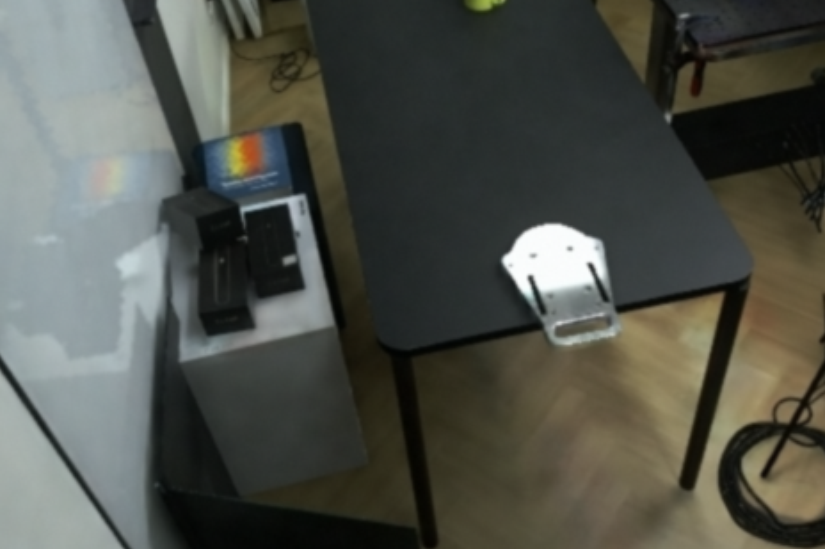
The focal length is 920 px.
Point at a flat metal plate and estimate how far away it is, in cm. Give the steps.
Pixel: (541, 254)
Edges: (521, 297), (607, 276)
Span in pixels = sqrt((607 - 521)^2 + (297 - 276)^2) = 89 px
True span: about 15.9 cm
Depth = focal length * true span / span in pixels = 920 * 15.9 / 89 = 164.4 cm
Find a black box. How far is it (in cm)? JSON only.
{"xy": [221, 286], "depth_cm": 187.6}
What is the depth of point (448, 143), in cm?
193.6
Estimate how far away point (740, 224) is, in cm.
275.4
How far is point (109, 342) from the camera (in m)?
1.532
